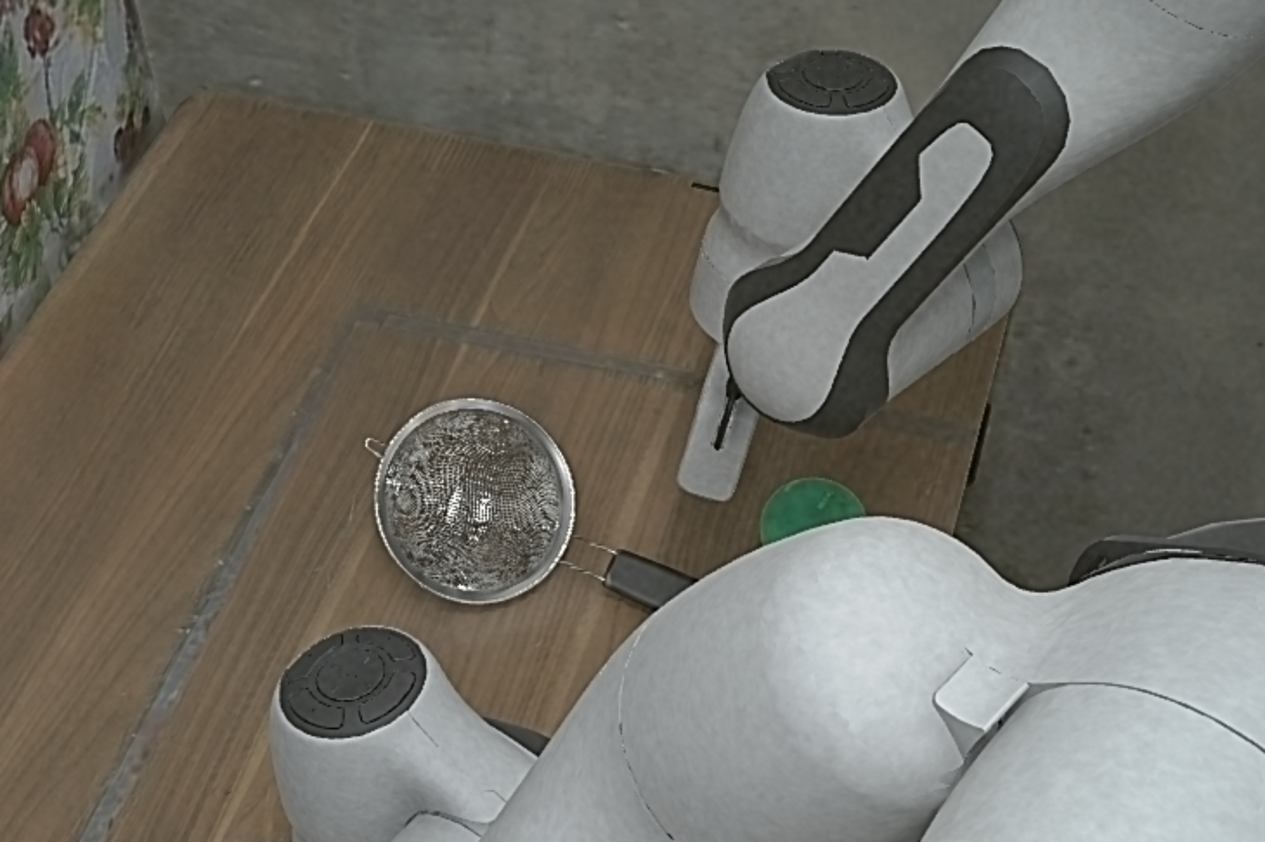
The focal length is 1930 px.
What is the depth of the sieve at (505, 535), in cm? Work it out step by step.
True size ≈ 12.4 cm
Opposite edges: (445, 598), (569, 471)
Size in the image = √((569 - 445)² + (598 - 471)²) = 177 px
Distance from the camera = focal length × true size / size in the image = 1930 × 12.4 / 177 = 135.2 cm
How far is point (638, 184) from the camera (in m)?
1.608
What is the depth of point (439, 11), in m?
1.577
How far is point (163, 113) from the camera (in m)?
1.773
